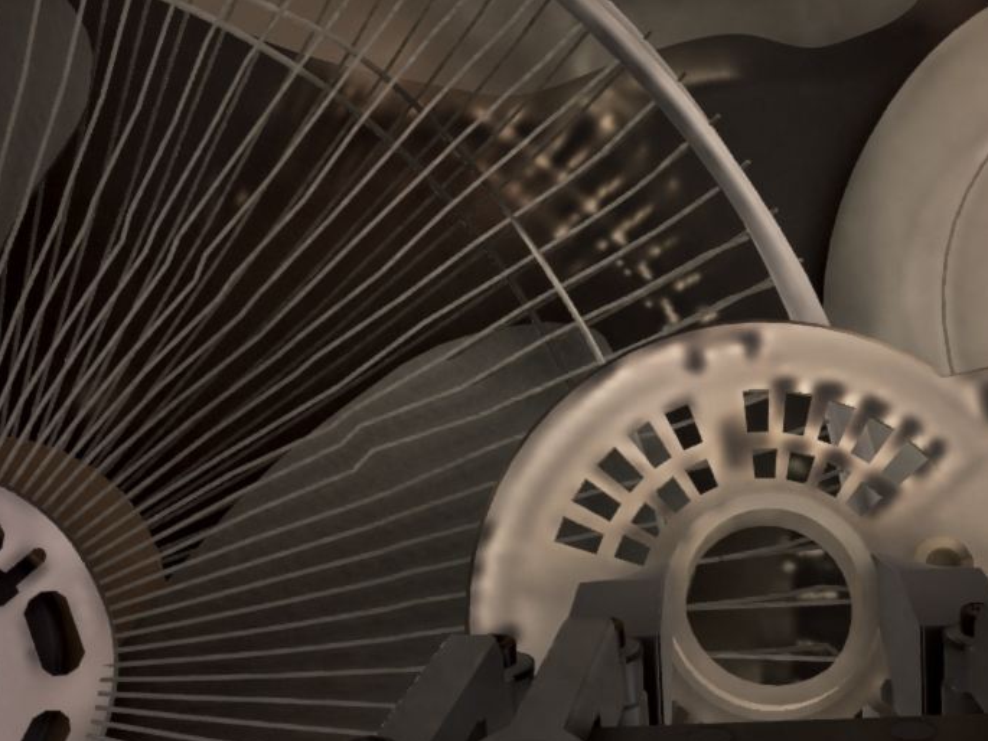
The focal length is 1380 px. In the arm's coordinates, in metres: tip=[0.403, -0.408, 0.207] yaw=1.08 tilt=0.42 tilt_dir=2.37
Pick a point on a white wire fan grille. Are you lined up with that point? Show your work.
White wire fan grille: pixel (80, 581)
Where the gripper would land: (693, 622)
Gap right in the picture ≈ -0.138 m
Gap up in the picture ≈ 0.009 m
Picture right, in the arm's axes = (cos(yaw), sin(yaw)) = (cos(1.08), sin(1.08)) = (0.471, 0.882)
Picture up, in the arm's axes = (-sin(yaw), cos(yaw)) = (-0.882, 0.471)
Move = gap right × picture right + gap up × picture up = -0.138 × (0.471, 0.882) + 0.009 × (-0.882, 0.471) = (-0.073, -0.117) m
Target = tip + move = (0.403, -0.408) + (-0.073, -0.117) = (0.330, -0.525) m
Distance to move = √((-0.073)² + (-0.117)²) = 0.138 m
Lined up (within 0.02 m)? 0.138 ≥ 0.02, so no
